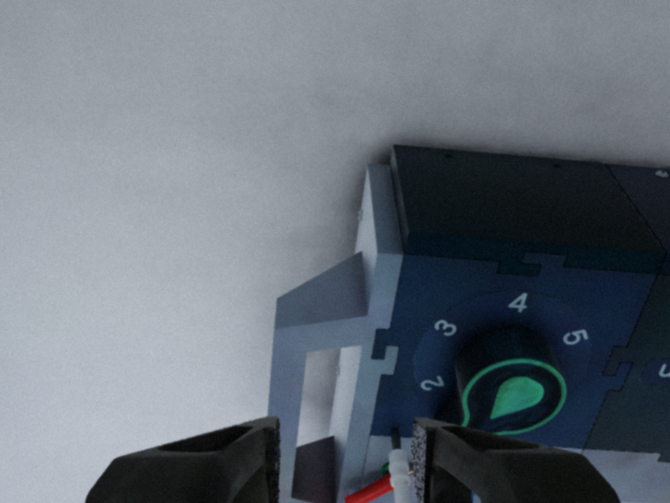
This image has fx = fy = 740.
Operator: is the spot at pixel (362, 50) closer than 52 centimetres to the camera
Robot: yes
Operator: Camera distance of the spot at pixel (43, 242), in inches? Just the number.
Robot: 14.6
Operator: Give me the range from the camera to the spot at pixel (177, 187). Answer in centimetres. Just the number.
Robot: 35.5
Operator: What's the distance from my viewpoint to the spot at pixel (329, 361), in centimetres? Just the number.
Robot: 41.9
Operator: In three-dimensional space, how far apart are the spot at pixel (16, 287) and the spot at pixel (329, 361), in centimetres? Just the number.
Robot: 17.4
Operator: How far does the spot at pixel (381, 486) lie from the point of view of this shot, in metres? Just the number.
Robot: 0.343
